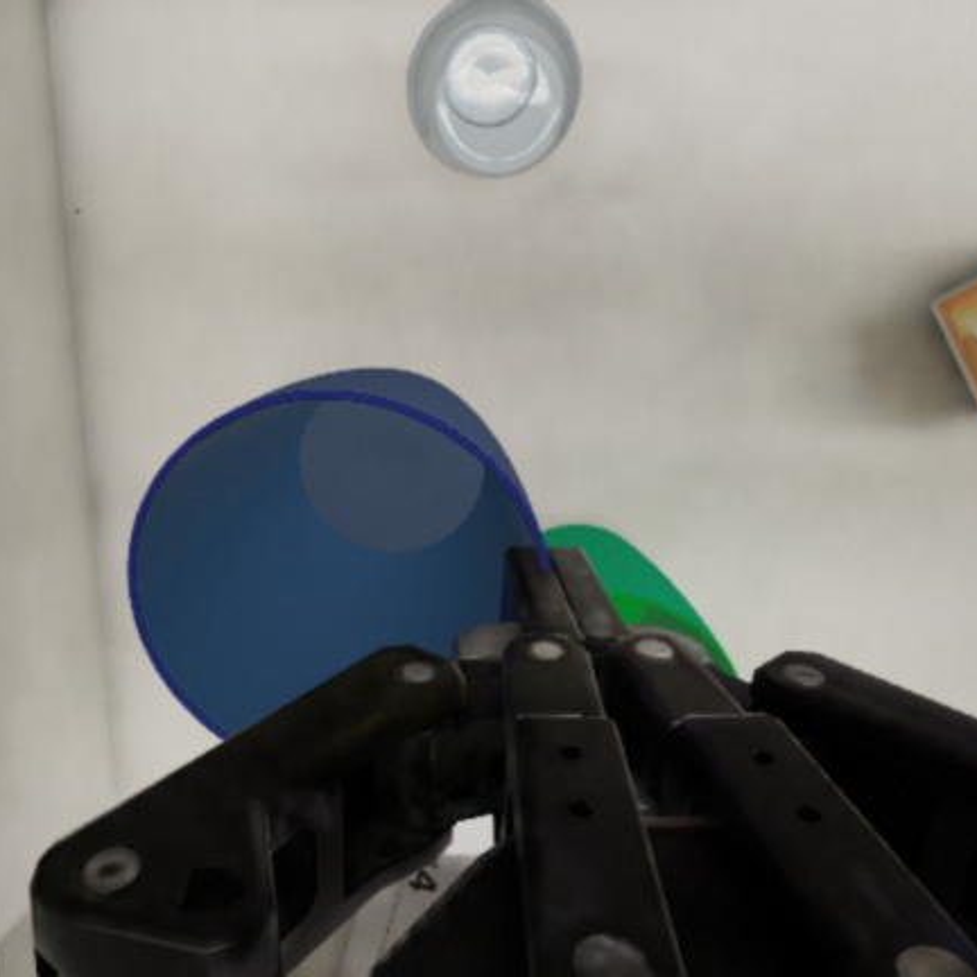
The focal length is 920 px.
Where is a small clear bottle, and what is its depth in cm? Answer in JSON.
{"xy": [476, 107], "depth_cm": 16.4}
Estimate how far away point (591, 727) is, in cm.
10.1
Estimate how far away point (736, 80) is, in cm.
26.1
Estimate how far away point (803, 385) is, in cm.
28.7
